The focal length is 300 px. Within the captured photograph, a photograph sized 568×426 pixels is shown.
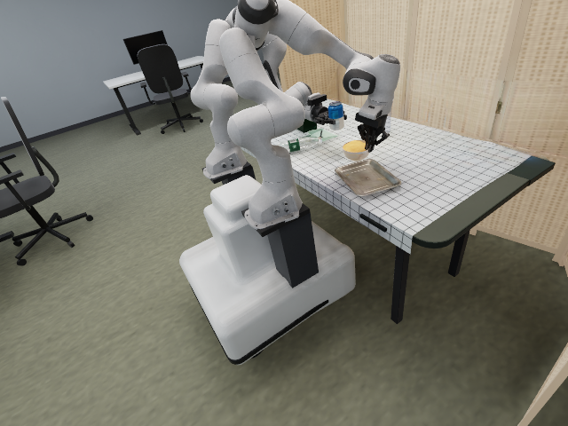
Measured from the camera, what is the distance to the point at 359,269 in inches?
70.21

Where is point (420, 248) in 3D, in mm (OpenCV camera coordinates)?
(834, 214, 1838)

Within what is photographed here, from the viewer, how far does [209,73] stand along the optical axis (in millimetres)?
1268

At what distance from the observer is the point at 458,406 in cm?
116.0

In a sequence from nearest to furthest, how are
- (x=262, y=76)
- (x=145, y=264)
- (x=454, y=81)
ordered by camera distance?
(x=262, y=76)
(x=454, y=81)
(x=145, y=264)

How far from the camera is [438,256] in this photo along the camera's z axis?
5.771ft

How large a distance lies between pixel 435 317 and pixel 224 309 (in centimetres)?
101.6

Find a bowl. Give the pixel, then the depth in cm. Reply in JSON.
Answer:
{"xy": [349, 150], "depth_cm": 121.9}

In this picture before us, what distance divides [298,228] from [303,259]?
0.167 meters

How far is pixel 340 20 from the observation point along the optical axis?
2.067 meters

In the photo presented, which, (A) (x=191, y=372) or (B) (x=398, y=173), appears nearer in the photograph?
(B) (x=398, y=173)

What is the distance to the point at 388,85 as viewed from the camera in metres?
0.980

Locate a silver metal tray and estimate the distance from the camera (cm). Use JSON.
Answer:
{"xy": [377, 178], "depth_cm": 120.9}

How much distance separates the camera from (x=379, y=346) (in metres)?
1.397

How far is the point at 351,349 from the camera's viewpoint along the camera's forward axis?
1409mm

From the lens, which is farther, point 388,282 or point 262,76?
point 388,282

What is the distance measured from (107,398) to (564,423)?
1861 millimetres

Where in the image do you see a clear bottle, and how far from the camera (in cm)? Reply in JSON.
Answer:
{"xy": [303, 145], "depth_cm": 150.8}

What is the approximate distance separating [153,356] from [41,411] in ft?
1.742

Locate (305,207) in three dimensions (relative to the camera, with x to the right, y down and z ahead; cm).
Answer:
(8.0, -2.1, 110.9)
